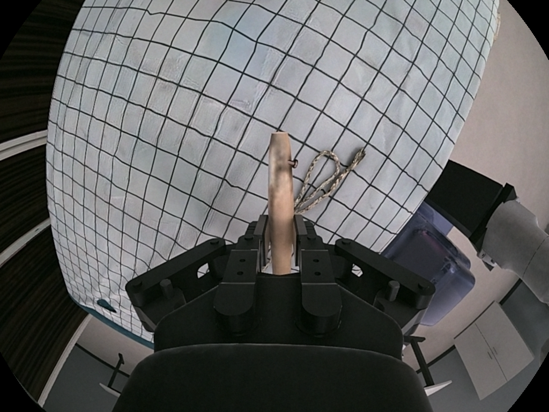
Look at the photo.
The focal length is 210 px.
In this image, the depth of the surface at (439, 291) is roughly 14.5 inches.
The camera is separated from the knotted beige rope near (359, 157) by 10.6 inches.
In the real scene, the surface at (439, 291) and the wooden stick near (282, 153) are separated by 20.0 inches, point to point.
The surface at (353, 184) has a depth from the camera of 11.7 inches.
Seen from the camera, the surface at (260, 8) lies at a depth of 7.6 inches.
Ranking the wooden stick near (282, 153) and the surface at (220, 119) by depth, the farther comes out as the surface at (220, 119).
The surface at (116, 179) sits 11.7 inches from the camera.
